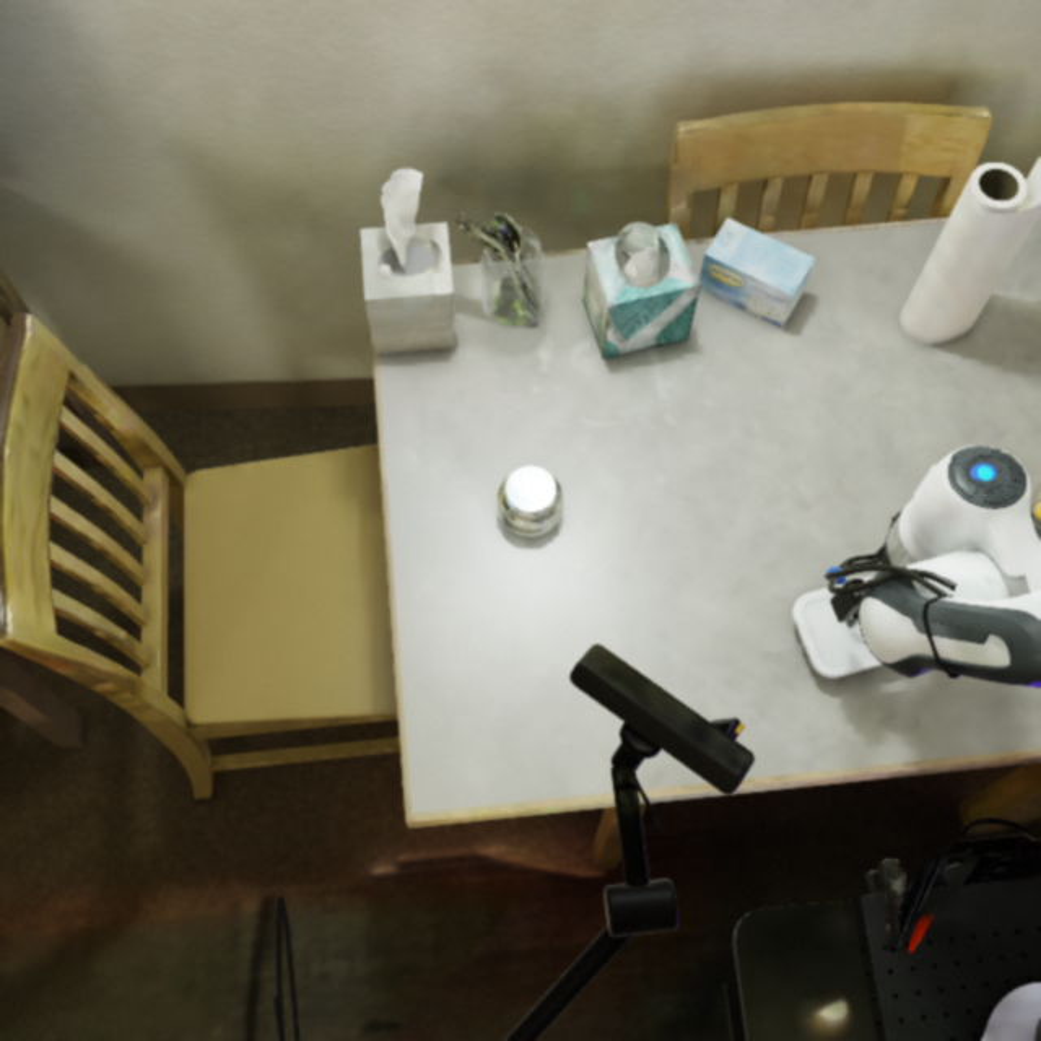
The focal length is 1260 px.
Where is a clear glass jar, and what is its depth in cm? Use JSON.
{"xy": [521, 295], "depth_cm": 160.2}
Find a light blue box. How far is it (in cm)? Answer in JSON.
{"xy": [765, 261], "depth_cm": 163.4}
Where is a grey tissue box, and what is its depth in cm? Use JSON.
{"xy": [396, 265], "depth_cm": 157.3}
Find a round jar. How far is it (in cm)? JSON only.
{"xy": [537, 522], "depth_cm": 152.8}
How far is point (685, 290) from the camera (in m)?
1.565
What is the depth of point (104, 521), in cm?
239.6
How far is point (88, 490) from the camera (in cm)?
164.2
